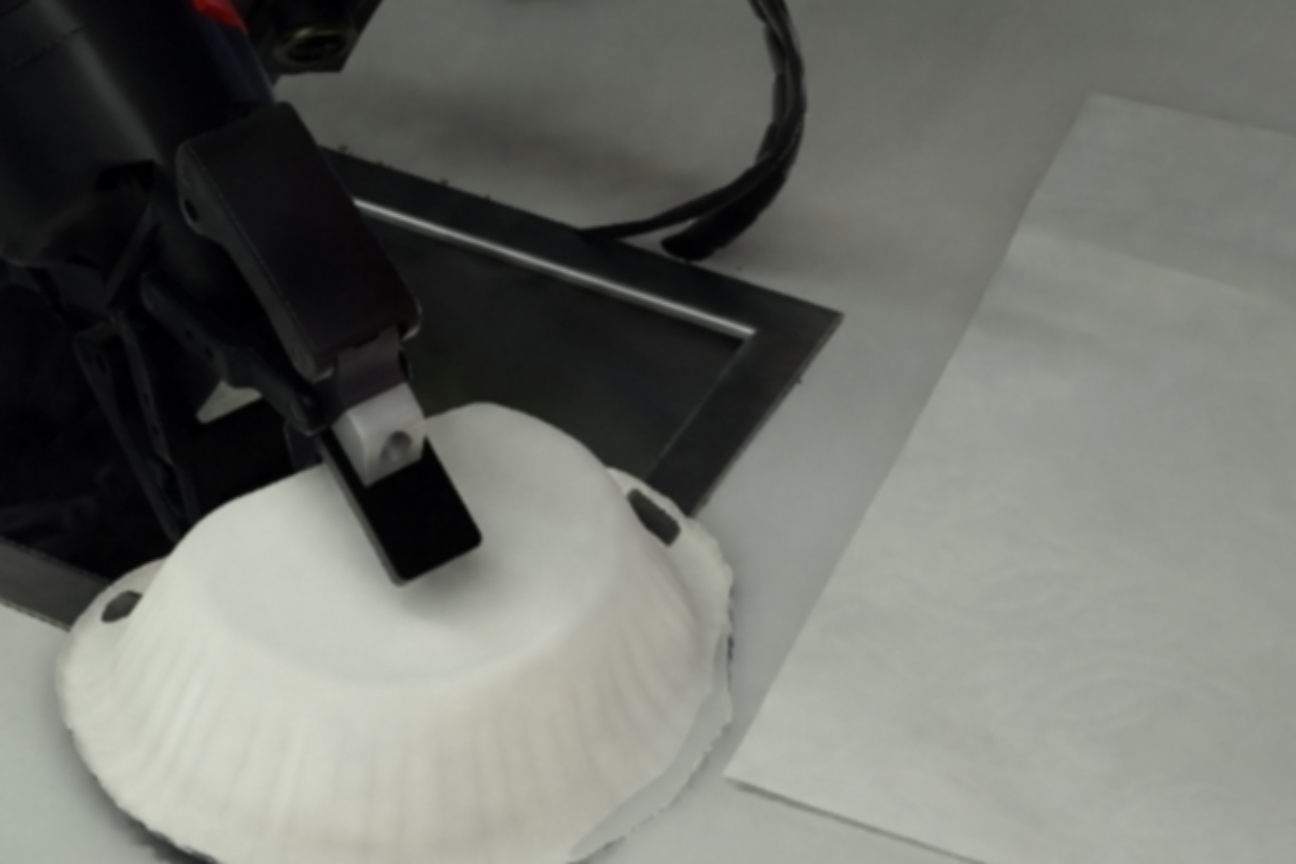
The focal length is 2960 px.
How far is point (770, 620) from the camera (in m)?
0.697
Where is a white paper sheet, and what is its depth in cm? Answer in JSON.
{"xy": [1272, 610], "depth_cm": 69.3}
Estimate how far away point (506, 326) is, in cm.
81.6
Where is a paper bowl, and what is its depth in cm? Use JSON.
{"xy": [384, 790], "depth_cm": 63.4}
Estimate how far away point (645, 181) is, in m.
0.824
